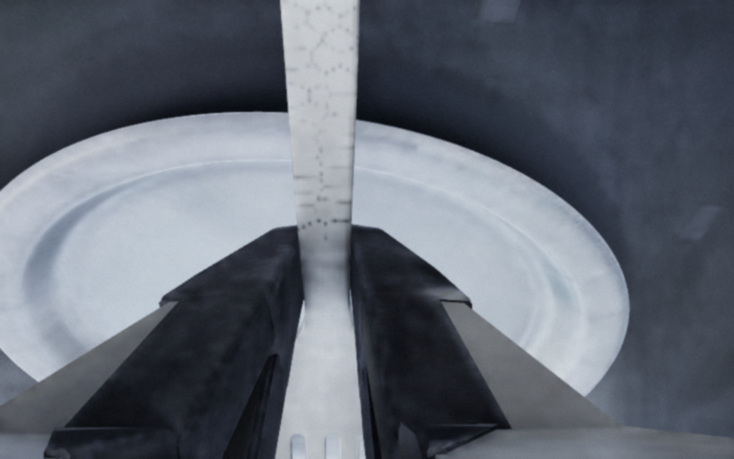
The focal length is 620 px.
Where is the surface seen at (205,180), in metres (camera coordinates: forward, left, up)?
(0.206, 0.054, 0.016)

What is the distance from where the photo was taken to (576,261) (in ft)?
0.686

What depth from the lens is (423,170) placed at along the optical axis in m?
0.177

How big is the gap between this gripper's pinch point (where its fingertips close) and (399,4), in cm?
7.9

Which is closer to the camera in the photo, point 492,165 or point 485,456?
point 485,456

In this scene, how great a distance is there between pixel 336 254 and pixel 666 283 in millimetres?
196

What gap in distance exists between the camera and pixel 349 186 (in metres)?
0.096

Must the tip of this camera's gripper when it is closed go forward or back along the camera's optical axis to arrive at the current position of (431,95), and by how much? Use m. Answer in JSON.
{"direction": "forward", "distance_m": 0.069}

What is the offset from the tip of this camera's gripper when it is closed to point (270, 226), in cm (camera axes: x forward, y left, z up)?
(11.4, 2.8, 0.6)

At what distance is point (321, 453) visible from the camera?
122mm

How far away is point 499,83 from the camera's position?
176 mm

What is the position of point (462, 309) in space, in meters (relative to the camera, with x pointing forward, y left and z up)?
(0.077, -0.012, -0.010)

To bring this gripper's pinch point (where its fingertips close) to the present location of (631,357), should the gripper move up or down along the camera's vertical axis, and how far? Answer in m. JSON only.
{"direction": "down", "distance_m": 0.057}

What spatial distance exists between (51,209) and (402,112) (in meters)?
0.115

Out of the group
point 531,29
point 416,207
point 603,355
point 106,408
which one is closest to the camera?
point 106,408

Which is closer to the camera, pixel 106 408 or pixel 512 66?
pixel 106 408

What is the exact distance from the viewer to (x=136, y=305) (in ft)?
0.877

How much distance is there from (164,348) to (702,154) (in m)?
0.185

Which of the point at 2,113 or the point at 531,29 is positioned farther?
the point at 2,113

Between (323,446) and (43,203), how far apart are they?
126 millimetres

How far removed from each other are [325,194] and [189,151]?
0.294 ft

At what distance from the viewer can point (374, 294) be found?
0.079 metres

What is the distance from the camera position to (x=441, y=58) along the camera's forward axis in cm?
17.0

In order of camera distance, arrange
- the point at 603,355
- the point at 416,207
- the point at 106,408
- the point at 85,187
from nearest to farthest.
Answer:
the point at 106,408, the point at 85,187, the point at 416,207, the point at 603,355

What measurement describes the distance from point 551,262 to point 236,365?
17.1 centimetres

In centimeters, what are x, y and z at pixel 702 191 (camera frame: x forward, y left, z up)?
(20.8, -11.3, 1.3)

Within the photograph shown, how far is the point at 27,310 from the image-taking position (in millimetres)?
249
